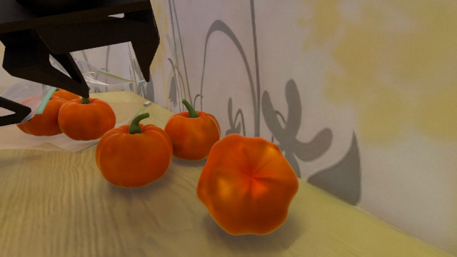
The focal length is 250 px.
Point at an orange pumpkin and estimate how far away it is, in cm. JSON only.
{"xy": [141, 152], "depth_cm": 24.9}
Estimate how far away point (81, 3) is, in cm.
14.7
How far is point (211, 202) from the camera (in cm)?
18.6
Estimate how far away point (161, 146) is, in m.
0.267
